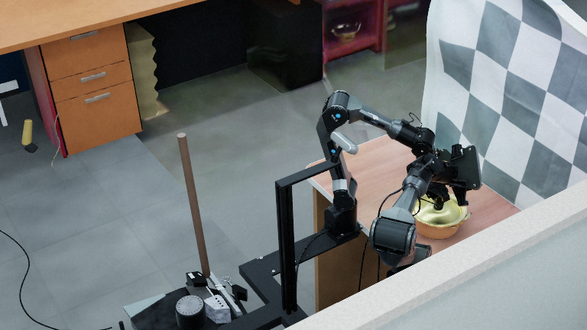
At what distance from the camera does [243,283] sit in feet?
9.933

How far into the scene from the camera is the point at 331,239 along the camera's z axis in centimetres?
213.6

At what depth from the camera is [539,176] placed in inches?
83.53

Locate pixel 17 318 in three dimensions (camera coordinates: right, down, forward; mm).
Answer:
(-1121, 624, 2909)

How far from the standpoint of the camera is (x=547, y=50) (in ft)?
6.587

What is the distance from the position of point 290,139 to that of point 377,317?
2969mm

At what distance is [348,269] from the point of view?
2.748m

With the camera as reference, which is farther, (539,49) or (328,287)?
(328,287)

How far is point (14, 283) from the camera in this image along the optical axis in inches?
121.03

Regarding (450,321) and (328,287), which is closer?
(450,321)

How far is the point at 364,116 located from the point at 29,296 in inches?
72.28

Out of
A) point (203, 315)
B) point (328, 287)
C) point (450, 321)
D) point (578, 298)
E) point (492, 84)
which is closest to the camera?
point (450, 321)

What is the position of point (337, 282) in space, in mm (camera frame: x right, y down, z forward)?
(169, 451, 2748)

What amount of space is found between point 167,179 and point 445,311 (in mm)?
2711

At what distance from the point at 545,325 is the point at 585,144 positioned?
2.514 ft

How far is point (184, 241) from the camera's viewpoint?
3.263m

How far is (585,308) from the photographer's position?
1.400 m
